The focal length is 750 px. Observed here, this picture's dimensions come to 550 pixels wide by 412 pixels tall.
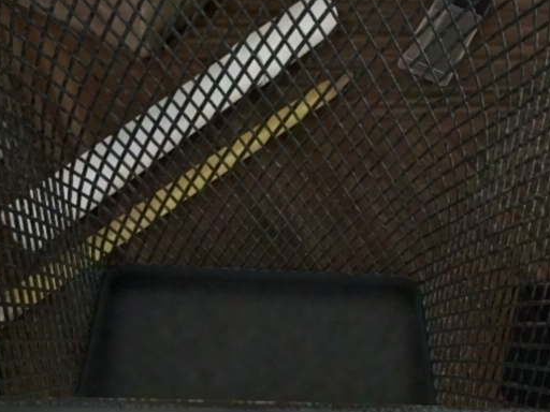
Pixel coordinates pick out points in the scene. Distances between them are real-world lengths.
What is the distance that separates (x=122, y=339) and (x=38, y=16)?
0.550ft

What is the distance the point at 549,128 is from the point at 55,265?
0.272 feet

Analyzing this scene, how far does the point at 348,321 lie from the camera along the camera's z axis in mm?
152

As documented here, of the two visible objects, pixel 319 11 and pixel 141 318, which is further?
pixel 319 11

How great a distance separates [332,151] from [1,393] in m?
0.067

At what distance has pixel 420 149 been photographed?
257 millimetres

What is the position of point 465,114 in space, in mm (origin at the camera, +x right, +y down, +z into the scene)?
(69, -33, 273)

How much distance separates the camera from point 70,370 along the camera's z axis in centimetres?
13.3

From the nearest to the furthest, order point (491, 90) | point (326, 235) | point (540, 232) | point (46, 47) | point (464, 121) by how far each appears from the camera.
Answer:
point (464, 121)
point (326, 235)
point (540, 232)
point (46, 47)
point (491, 90)

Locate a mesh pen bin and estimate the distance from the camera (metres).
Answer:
[256,408], 0.025 metres

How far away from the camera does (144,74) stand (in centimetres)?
12.3

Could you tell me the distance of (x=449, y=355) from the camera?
20.5 centimetres

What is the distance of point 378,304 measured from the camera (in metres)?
0.154

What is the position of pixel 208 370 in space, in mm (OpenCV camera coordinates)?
(-13, 32, 143)

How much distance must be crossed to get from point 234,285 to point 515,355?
2.51 inches

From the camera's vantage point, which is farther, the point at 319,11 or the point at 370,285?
the point at 319,11

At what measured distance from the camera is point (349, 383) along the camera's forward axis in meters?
0.142

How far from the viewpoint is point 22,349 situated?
0.115 m
